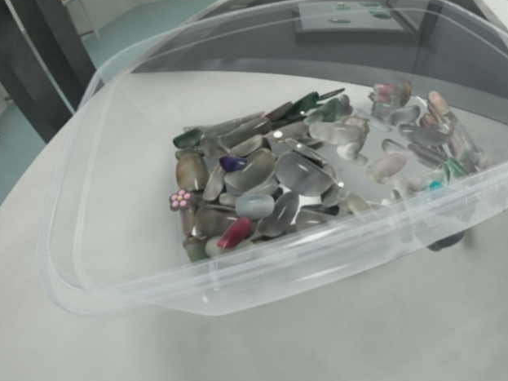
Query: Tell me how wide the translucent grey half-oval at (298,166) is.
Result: 13 millimetres
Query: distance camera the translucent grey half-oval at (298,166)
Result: 101 millimetres
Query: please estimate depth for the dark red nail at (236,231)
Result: 91 millimetres
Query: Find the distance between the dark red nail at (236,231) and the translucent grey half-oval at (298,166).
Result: 32 millimetres
